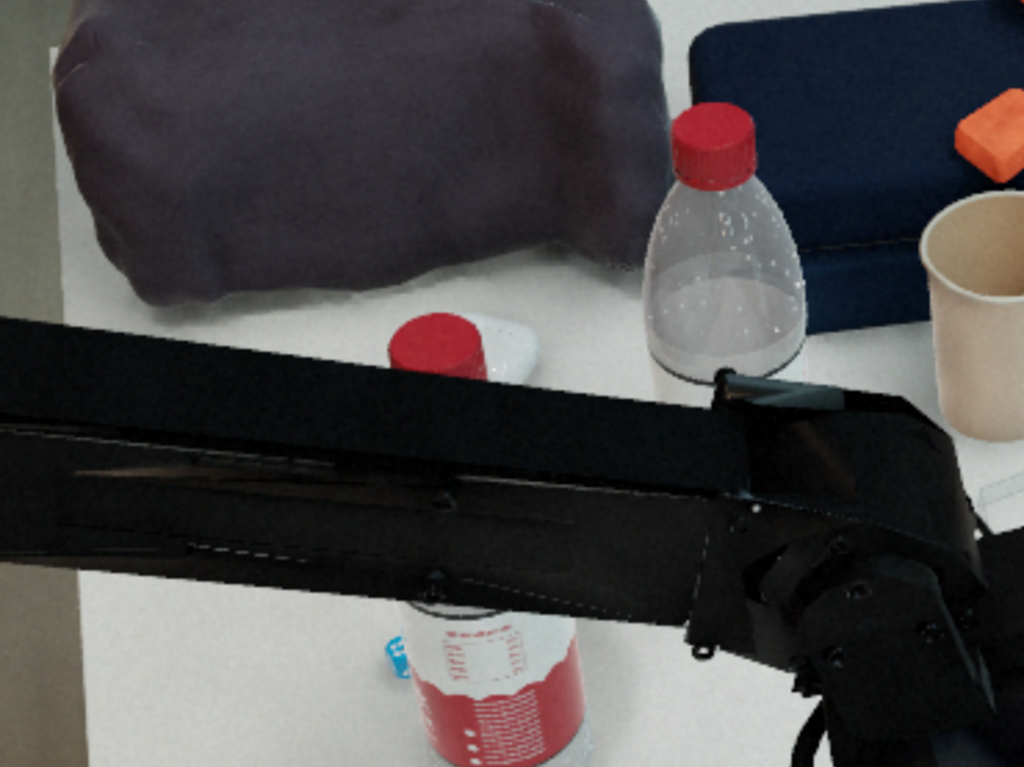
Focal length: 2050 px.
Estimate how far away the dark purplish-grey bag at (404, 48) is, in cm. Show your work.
Actual size ~ 28.0 cm
Opposite edges: (52, 77), (661, 27)
Size in the image = sqrt((661 - 52)**2 + (77 - 27)**2) = 611 px
Depth = focal length * actual size / size in the image = 2050 * 28.0 / 611 = 93.9 cm
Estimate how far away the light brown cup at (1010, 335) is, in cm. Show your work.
Actual size ~ 11.3 cm
Opposite edges: (1010, 191), (1010, 443)
Size in the image = 443 - 191 = 252 px
Depth = focal length * actual size / size in the image = 2050 * 11.3 / 252 = 91.9 cm
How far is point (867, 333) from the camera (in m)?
0.987
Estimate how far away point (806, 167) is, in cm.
94.5
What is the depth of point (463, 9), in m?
0.951
